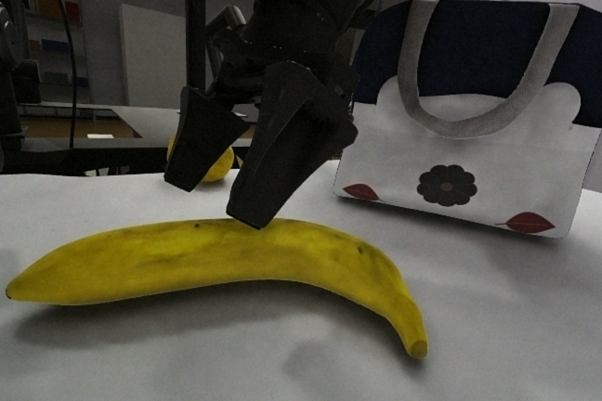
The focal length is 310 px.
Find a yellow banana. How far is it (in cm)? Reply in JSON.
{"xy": [294, 249], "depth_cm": 18.0}
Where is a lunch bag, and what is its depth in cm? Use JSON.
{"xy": [485, 154], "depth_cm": 30.0}
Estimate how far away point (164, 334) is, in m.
0.148
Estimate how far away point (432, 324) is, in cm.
17.6
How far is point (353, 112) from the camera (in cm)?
34.0
